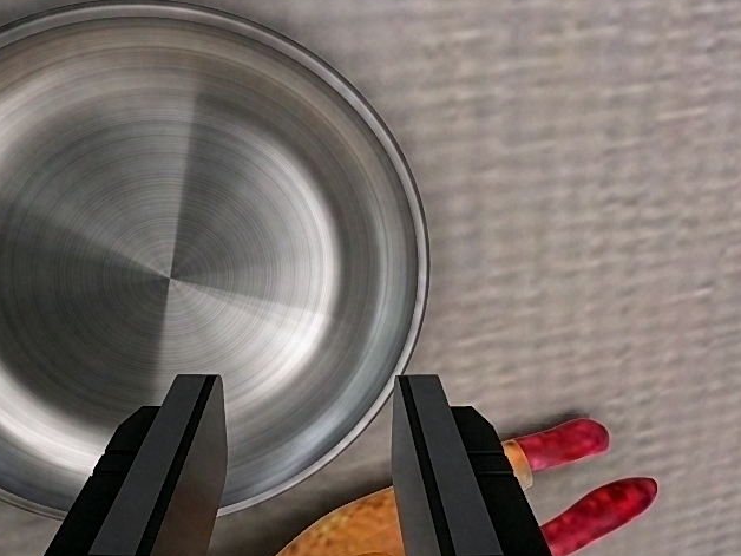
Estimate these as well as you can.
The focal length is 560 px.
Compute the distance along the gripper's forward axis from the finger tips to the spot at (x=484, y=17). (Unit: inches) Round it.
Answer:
Close to 3 inches.
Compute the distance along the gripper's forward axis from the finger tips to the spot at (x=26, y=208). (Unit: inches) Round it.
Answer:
Close to 2 inches.
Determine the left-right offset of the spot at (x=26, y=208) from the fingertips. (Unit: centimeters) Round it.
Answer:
7 centimeters left to line up with the spot at (x=26, y=208).
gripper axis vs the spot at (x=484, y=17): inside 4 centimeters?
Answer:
nope
